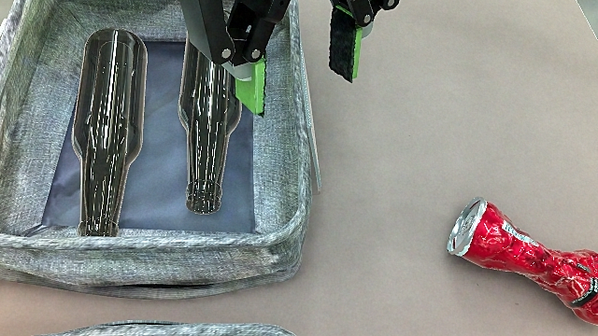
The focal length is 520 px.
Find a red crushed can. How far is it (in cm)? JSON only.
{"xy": [493, 242], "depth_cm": 38.1}
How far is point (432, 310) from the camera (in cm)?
39.5
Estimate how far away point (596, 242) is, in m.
0.449
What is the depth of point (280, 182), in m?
0.422
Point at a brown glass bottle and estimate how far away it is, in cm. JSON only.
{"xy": [124, 54], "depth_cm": 42.8}
